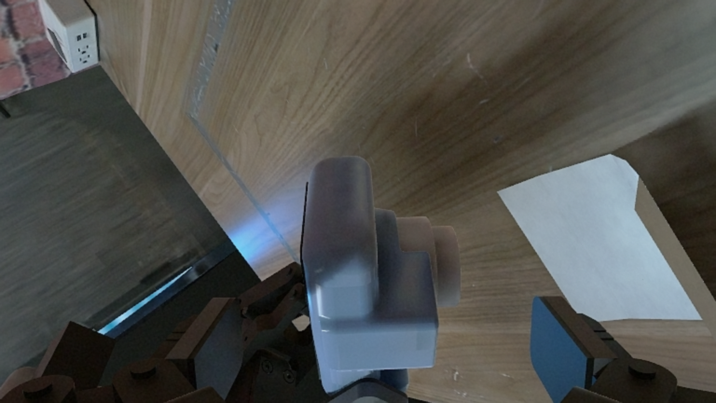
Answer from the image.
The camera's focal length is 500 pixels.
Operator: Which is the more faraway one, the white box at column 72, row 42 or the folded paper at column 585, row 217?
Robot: I'd go with the white box.
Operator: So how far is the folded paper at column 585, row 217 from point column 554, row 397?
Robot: Around 171 mm.
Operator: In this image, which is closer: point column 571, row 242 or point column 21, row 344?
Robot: Pretty sure it's point column 571, row 242.
